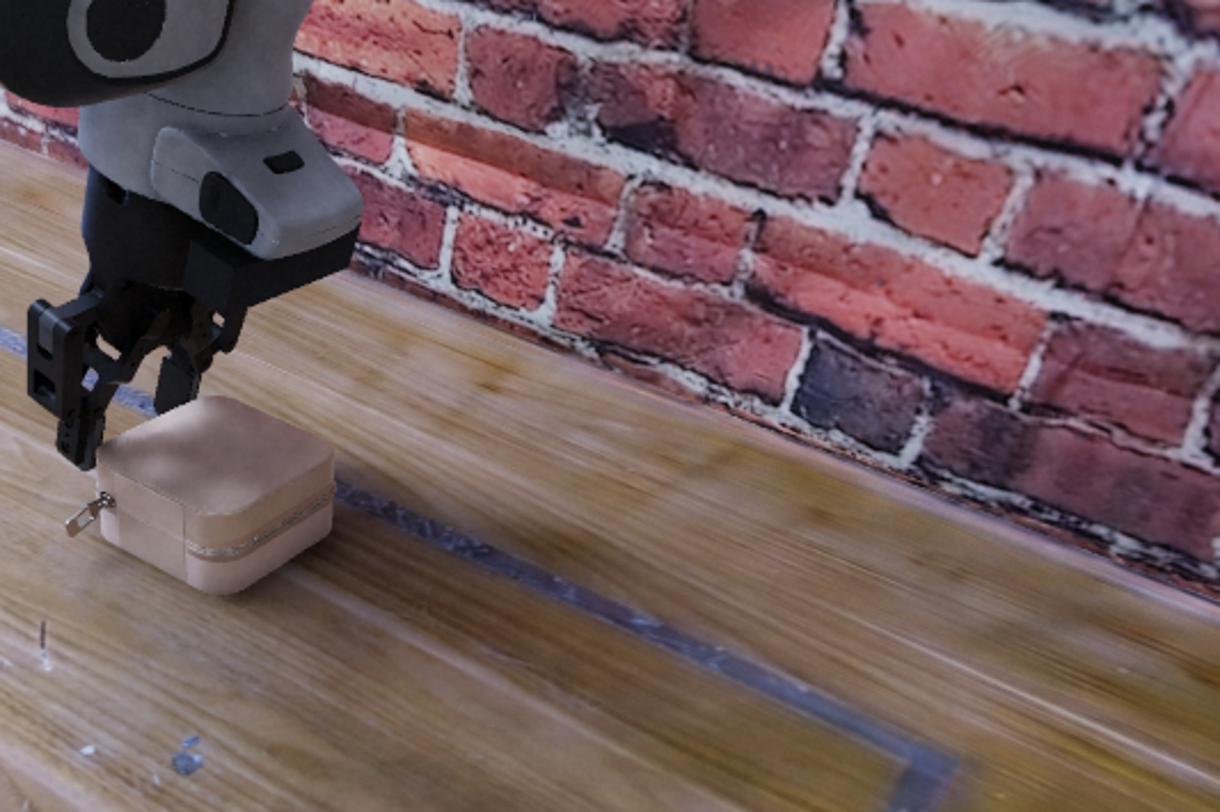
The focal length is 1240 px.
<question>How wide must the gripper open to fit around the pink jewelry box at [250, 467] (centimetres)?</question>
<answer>12.5 cm</answer>
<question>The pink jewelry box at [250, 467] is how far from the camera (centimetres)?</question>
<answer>63.8 cm</answer>
